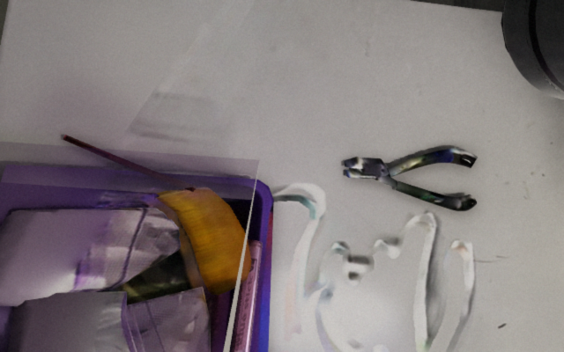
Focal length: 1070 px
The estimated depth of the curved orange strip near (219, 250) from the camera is eighty-two centimetres.
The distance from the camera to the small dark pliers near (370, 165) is eighty-seven centimetres.
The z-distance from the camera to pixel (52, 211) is eighty-three centimetres.
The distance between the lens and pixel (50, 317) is seventy-nine centimetres.
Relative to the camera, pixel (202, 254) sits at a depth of eighty-three centimetres.
